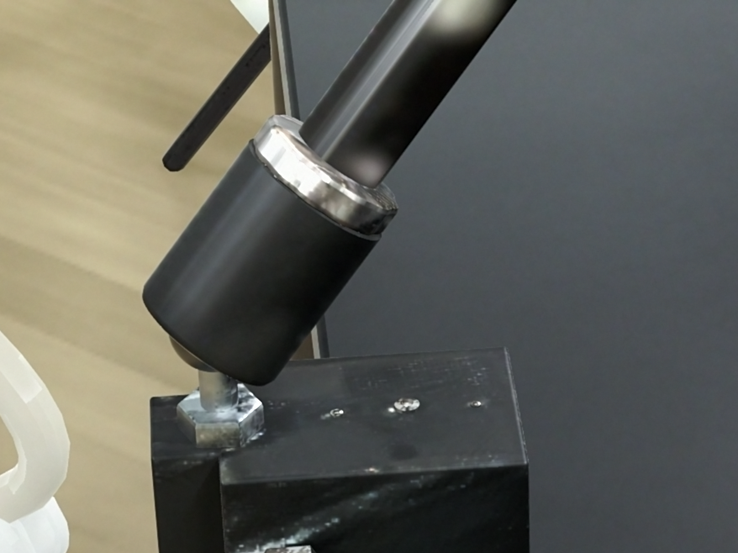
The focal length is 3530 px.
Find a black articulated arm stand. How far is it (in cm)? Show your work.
Pixel: (284, 473)
Edge pixels: (149, 409), (516, 399)
Size in the image = √((516 − 149)² + (409 − 399)²) = 367 px
Real size ≈ 7.7 cm
Depth = focal length × real size / size in the image = 3530 × 7.7 / 367 = 74.1 cm
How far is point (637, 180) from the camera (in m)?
0.89
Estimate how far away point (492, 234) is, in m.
0.87
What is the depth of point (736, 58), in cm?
94.0
